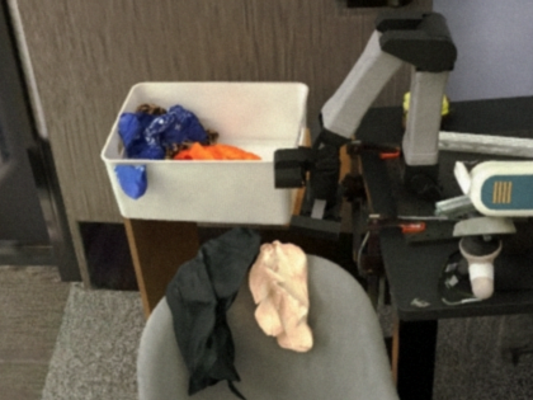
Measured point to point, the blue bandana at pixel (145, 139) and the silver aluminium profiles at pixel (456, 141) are 0.63 m apart.
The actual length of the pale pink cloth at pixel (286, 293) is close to 0.19 m.
